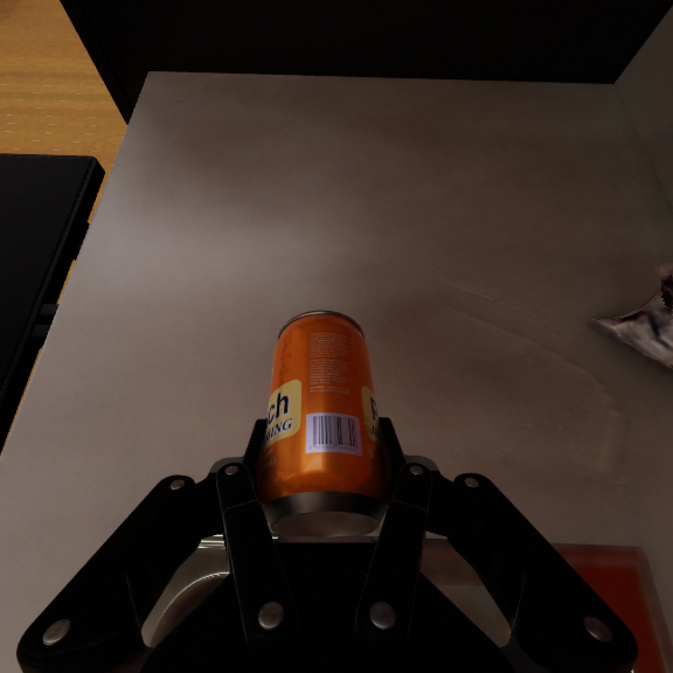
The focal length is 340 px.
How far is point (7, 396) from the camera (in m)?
0.33
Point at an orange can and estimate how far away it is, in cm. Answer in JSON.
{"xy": [346, 470], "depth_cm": 13.0}
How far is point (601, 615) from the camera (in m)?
0.08
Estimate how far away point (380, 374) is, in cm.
28.7
